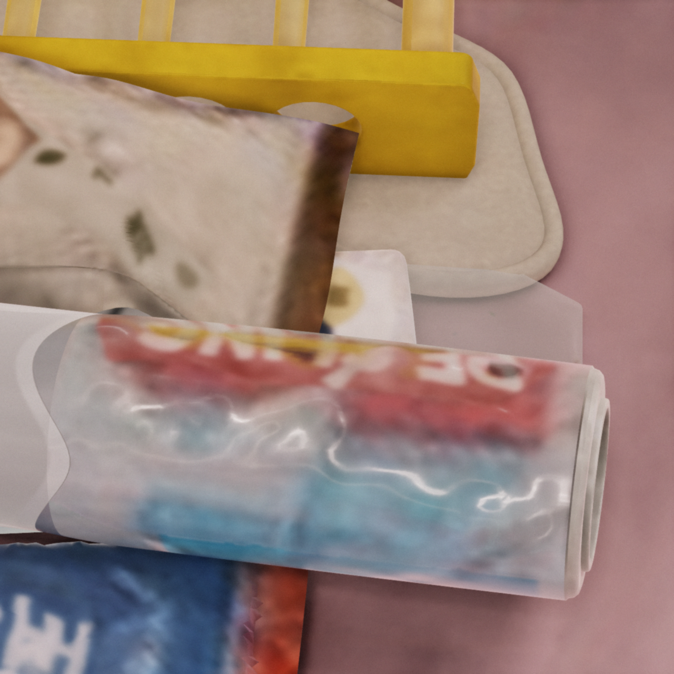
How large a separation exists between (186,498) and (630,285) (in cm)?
14.8

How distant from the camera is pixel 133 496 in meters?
0.483

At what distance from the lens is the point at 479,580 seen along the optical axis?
0.480 meters

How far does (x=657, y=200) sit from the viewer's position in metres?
0.599

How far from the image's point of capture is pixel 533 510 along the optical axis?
1.536 ft

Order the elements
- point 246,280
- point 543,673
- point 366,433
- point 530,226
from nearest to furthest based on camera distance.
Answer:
point 366,433, point 543,673, point 246,280, point 530,226

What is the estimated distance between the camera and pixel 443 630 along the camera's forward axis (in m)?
0.518

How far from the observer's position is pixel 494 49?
2.075ft

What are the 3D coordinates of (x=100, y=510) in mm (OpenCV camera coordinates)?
(-47, 34, 486)

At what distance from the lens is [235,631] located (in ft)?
1.632

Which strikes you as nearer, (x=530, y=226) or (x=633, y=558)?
(x=633, y=558)

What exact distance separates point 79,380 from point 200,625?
5.6cm

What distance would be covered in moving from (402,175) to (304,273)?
53 mm

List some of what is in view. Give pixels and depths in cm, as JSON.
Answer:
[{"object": "plastic wrap roll", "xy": [344, 473], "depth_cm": 47.3}]

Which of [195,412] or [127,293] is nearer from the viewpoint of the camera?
[195,412]

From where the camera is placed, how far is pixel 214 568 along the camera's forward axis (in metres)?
0.505

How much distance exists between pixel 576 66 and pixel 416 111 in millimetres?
74

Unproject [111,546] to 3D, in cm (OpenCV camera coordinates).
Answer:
(-4.7, 4.3, 50.9)
